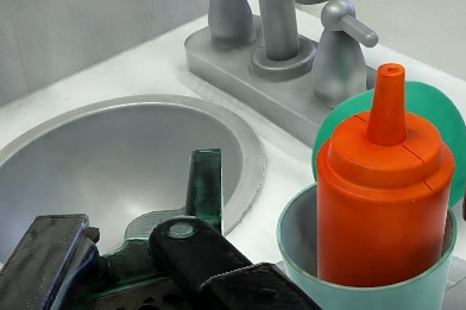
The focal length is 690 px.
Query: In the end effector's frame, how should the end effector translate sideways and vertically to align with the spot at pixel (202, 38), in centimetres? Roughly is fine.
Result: left by 4 centimetres, then down by 4 centimetres
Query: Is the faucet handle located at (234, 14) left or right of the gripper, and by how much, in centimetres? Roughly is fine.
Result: left by 2 centimetres
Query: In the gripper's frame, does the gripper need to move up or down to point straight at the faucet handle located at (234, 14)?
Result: down
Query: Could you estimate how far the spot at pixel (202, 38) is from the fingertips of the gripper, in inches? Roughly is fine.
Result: 11 inches
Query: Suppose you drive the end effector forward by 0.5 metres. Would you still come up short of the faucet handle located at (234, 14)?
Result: no
